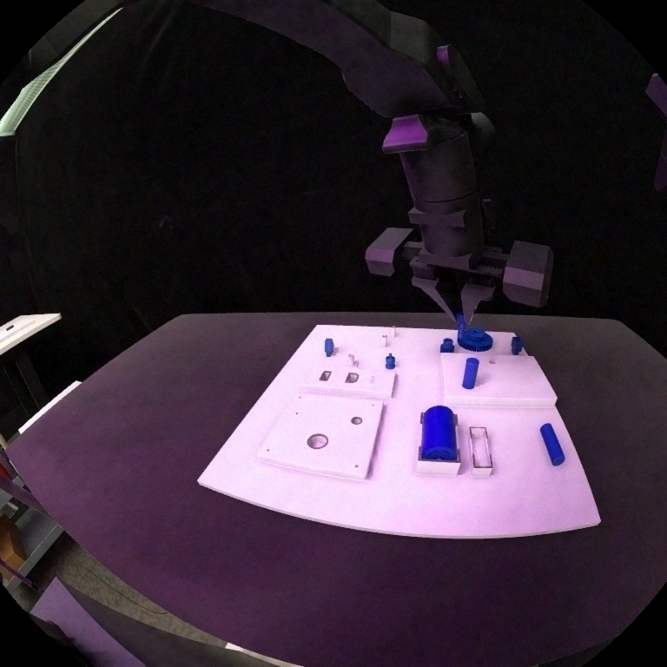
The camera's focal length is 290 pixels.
How far back from the lens is the desk at (21, 357) (millimeters)? Digits only.
791
Between the spot at (373, 637) and the blue round disc at (471, 341), what's closest to the camera?
spot at (373, 637)
Can you tell how far the large blue cylinder at (444, 429) is from the camera (millimeters)? Digits only.
237
Is the spot at (608, 381) nearer to the camera than the small blue cylinder at (552, 445), or the other way round?
small blue cylinder at (552, 445)
How far off is the task board at (297, 451) from whoever took this picture (millimeters)? Digits only.
263
Would you say the spot at (363, 67) or the spot at (146, 470) is farther from the camera?
spot at (146, 470)
